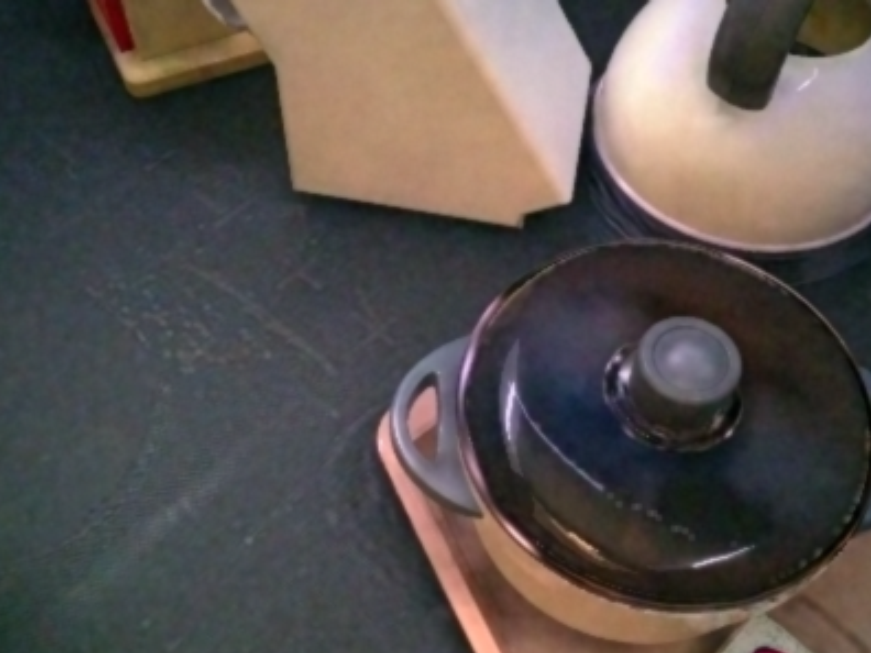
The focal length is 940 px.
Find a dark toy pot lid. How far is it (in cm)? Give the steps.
Position in the image: (649, 473)
Endpoints: (473, 329), (859, 523)
Apparent size = sqrt((859 - 473)**2 + (523 - 329)**2) = 432 px
Actual size ~ 11.4 cm
Distance = focal length * actual size / apparent size = 940 * 11.4 / 432 = 24.8 cm
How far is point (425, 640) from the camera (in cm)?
29.5
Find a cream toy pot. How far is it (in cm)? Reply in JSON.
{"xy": [443, 377], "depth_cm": 27.7}
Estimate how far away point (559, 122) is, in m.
0.345
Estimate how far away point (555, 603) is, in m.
0.272
